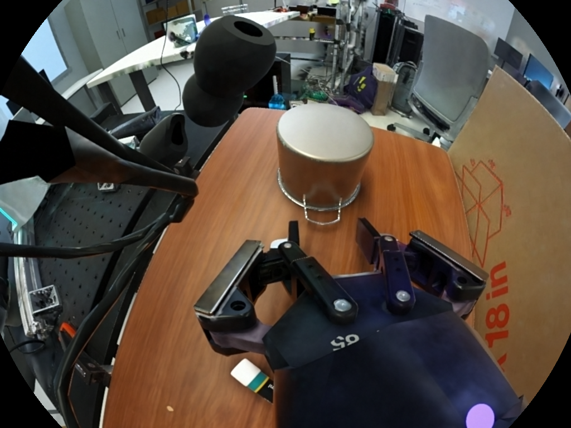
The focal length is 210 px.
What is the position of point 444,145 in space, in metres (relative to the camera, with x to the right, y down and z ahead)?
(1.208, -0.518, 1.244)

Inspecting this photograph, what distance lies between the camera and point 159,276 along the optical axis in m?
0.178

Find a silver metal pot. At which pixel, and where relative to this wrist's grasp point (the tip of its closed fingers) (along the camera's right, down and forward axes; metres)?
(312, 175), offset (-0.011, -0.044, 0.001)

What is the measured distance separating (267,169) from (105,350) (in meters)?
0.296

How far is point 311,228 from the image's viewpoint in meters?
0.203

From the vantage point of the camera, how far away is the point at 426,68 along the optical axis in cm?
83.6

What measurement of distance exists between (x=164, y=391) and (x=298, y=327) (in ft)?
0.549

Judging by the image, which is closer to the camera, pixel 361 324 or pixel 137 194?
pixel 361 324

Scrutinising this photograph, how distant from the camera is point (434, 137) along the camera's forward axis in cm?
120.9

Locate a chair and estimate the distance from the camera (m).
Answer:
[452,93], 0.746 m

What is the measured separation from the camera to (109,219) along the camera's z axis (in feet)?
0.731

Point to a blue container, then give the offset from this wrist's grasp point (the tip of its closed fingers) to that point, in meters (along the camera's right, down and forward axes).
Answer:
(276,102), offset (-0.098, -0.792, 1.184)

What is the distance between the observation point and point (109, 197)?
24.4 cm

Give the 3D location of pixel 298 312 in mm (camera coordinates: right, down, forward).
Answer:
(5, 39, 78)

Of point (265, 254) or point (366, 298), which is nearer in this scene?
point (366, 298)

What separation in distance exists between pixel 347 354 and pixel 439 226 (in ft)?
0.751

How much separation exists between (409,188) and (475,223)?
103 millimetres

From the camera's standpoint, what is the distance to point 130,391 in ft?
0.369

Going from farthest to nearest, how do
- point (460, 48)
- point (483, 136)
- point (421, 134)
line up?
point (421, 134) → point (460, 48) → point (483, 136)

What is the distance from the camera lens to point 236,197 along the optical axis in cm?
22.5
